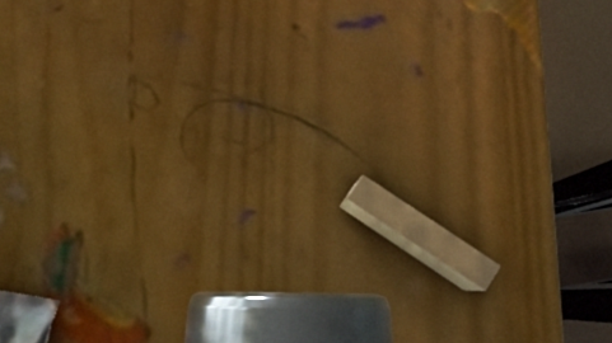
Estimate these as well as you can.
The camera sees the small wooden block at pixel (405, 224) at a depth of 0.226 meters.
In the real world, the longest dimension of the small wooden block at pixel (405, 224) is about 0.075 meters.
